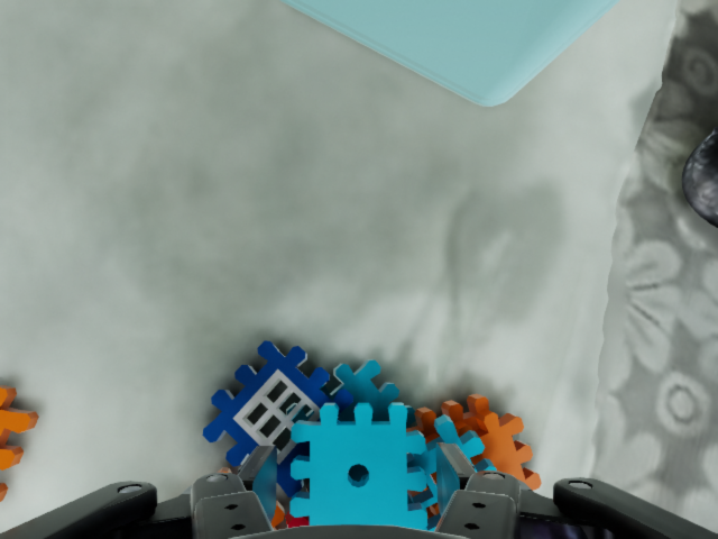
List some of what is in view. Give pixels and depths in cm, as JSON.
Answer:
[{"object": "teal block", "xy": [381, 487], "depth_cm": 15.7}, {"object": "orange block", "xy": [476, 401], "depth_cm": 18.7}, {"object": "blue block", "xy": [236, 414], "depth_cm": 16.9}]

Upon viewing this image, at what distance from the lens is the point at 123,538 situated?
9.5cm

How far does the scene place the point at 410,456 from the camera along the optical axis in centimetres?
16.8

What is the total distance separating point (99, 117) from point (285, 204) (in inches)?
3.35

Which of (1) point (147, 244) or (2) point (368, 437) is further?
(1) point (147, 244)

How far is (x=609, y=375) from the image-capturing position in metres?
0.22

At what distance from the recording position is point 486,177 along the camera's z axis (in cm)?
22.2

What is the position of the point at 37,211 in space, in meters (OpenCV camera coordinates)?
(-0.127, -0.023, 0.176)

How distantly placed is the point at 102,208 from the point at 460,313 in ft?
0.52

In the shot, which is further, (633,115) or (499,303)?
(633,115)

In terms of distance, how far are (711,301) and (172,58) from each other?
29.6 cm

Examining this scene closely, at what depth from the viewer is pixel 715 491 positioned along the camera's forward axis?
0.22 m

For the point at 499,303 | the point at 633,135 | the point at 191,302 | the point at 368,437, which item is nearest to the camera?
the point at 368,437

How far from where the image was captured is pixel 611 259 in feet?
0.75

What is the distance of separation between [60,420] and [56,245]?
0.07 meters

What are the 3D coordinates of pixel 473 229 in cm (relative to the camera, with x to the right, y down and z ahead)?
(5.6, -1.9, 21.5)

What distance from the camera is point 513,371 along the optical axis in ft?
0.68

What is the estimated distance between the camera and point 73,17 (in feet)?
0.63
